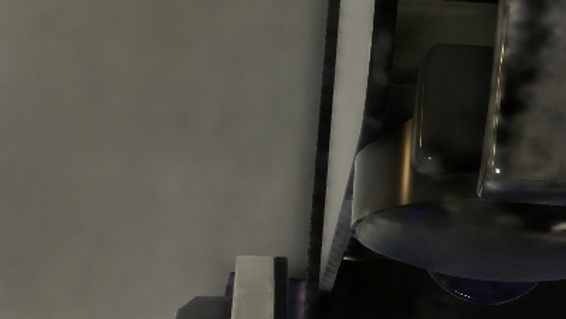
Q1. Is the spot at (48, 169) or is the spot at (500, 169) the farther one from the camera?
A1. spot at (48, 169)

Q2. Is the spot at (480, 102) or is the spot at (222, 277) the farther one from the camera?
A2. spot at (222, 277)

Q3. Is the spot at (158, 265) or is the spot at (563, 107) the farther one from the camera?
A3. spot at (158, 265)

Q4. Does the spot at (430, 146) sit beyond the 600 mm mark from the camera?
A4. No

